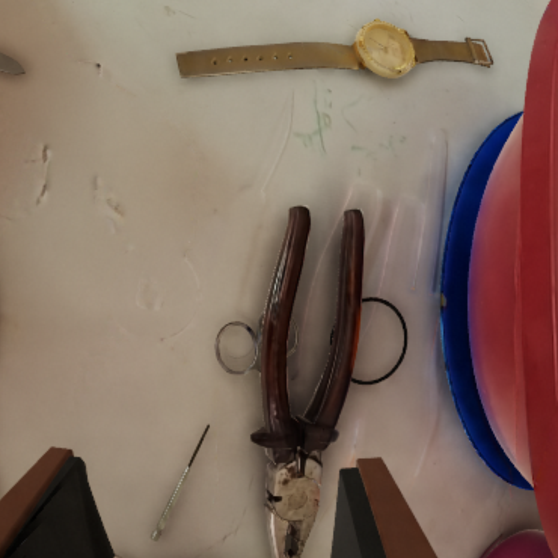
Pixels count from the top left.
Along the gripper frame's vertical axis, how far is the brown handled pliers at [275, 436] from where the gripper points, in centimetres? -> The gripper should go 5.3 cm down.
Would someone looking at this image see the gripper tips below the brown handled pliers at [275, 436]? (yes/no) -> Yes.
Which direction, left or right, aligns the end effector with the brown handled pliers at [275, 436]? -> right
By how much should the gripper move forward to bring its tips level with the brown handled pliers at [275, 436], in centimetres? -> I'd say 11.8 cm.
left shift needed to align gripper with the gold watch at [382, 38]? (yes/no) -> No
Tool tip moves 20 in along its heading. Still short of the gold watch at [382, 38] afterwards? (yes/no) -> No
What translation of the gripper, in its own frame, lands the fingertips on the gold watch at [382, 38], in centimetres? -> It's 7.8 cm right, 15.3 cm up and 19.6 cm forward in the gripper's frame.
